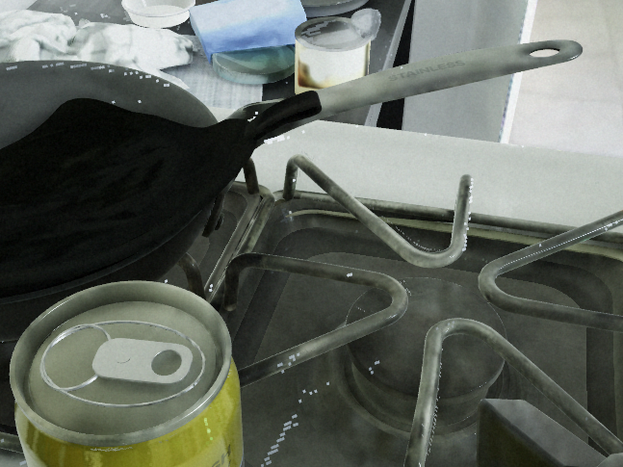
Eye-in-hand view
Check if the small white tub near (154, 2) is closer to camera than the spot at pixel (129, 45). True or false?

false

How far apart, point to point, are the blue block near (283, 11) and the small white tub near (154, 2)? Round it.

about 19 centimeters

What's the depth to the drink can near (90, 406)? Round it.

about 19 centimeters

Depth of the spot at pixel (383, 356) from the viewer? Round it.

about 39 centimeters

